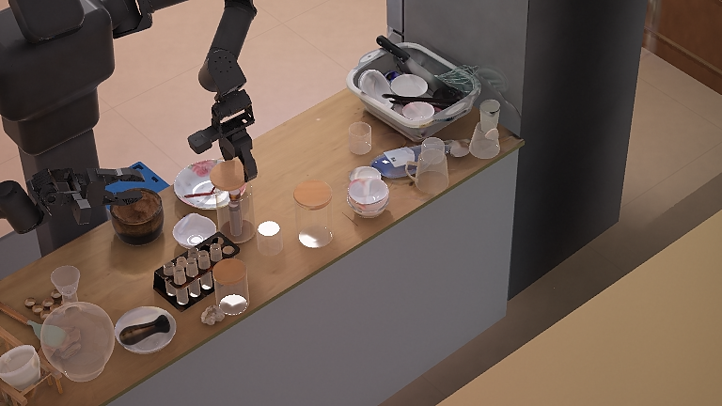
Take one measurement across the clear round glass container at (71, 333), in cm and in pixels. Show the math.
Actual size ≈ 18.0 cm
Edges: (46, 317), (108, 359)
Apparent size = √((108 − 46)² + (359 − 317)²) = 75 px
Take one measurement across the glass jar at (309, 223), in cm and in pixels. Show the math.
Actual size ≈ 9.8 cm
Edges: (295, 224), (332, 223)
Apparent size = √((332 − 295)² + (224 − 223)²) = 37 px
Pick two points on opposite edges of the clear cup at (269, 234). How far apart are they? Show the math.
Actual size ≈ 9.1 cm
Edges: (269, 221), (269, 255)
Apparent size = 255 − 221 = 34 px
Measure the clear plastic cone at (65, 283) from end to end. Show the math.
Actual size ≈ 7.2 cm
Edges: (65, 266), (65, 296)
Apparent size = 296 − 266 = 30 px
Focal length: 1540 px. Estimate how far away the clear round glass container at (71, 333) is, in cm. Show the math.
Distance = focal length × actual size ÷ apparent size = 1540 × 18.0 ÷ 75 = 369.6 cm
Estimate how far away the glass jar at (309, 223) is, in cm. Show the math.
Distance = focal length × actual size ÷ apparent size = 1540 × 9.8 ÷ 37 = 407.9 cm
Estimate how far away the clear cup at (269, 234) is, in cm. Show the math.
Distance = focal length × actual size ÷ apparent size = 1540 × 9.1 ÷ 34 = 412.2 cm
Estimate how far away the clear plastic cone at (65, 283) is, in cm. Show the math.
Distance = focal length × actual size ÷ apparent size = 1540 × 7.2 ÷ 30 = 369.6 cm
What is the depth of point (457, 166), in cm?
433.2
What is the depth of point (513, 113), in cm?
443.7
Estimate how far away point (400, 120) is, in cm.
431.3
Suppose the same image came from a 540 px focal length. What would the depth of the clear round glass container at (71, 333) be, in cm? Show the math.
Distance = focal length × actual size ÷ apparent size = 540 × 18.0 ÷ 75 = 129.6 cm
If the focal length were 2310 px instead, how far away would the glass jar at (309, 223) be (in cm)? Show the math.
Distance = focal length × actual size ÷ apparent size = 2310 × 9.8 ÷ 37 = 611.8 cm
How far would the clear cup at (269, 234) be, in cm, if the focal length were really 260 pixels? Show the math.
Distance = focal length × actual size ÷ apparent size = 260 × 9.1 ÷ 34 = 69.6 cm
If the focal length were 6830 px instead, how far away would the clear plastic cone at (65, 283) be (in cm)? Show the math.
Distance = focal length × actual size ÷ apparent size = 6830 × 7.2 ÷ 30 = 1639.2 cm
